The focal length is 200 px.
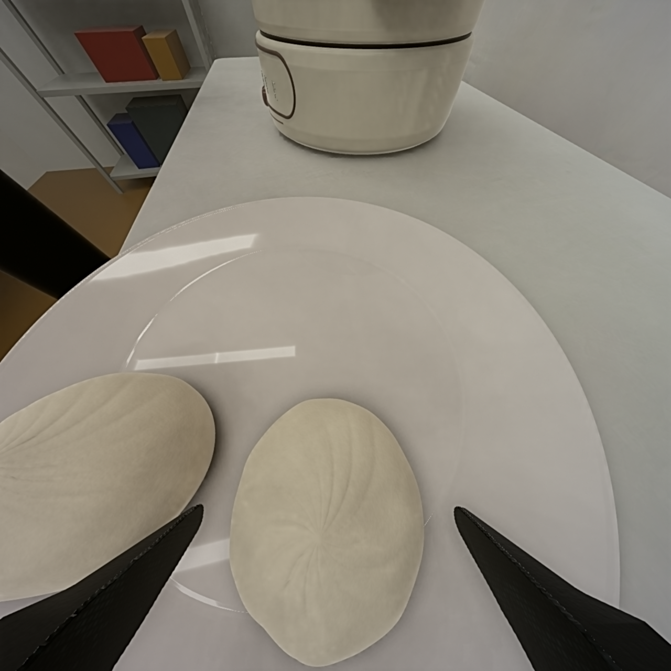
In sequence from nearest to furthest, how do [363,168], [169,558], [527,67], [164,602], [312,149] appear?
[169,558] < [164,602] < [363,168] < [312,149] < [527,67]

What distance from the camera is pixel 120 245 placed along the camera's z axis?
1.299 metres

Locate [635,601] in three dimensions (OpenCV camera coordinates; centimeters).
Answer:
(12.6, 11.2, 8.2)

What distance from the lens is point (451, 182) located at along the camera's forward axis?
0.794 feet

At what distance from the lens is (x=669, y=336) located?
141mm

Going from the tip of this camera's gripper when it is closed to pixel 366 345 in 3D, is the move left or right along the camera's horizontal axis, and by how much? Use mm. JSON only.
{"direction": "right", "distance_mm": 23}

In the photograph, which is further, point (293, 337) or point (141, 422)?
point (293, 337)

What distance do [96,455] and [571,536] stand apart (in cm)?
17.6

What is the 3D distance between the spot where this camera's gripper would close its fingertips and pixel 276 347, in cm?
8.6

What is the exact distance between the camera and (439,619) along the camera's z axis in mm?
72

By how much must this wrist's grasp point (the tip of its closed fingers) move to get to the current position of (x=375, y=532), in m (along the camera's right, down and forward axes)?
(0.013, -0.008, -0.020)

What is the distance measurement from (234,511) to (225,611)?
0.163ft

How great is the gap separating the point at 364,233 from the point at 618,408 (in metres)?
0.206

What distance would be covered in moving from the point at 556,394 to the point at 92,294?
293mm

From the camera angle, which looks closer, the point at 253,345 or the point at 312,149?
the point at 253,345

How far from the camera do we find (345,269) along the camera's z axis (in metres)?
0.162

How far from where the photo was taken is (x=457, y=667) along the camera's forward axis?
66mm

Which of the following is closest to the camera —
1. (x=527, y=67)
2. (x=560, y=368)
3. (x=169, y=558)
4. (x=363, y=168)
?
(x=169, y=558)

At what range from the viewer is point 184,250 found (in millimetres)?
161

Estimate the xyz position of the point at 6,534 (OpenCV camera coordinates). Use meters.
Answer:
(-0.090, 0.054, 0.053)

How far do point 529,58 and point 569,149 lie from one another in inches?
9.08

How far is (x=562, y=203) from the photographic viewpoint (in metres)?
0.220

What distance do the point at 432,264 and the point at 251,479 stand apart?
0.566 feet

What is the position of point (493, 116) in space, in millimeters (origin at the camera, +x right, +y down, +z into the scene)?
(281, -390, 348)

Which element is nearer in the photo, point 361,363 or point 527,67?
point 361,363

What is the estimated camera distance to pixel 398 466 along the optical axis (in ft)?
0.226

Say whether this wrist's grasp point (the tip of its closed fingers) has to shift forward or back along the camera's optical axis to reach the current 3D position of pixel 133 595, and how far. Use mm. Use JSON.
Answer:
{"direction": "back", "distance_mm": 29}
